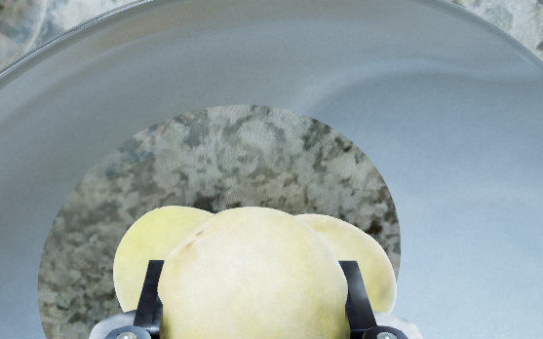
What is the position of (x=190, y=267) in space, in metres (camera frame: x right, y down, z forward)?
(-0.022, 0.026, 0.161)

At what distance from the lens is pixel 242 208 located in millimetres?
176

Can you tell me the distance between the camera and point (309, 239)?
0.553ft

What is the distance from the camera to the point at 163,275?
6.67 inches

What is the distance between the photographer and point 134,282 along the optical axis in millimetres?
236

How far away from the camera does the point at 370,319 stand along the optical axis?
163 millimetres

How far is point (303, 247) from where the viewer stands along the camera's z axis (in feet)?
0.536

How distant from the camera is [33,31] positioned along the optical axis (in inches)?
9.55

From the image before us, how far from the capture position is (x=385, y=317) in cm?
16.9

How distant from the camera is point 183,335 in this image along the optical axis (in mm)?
156
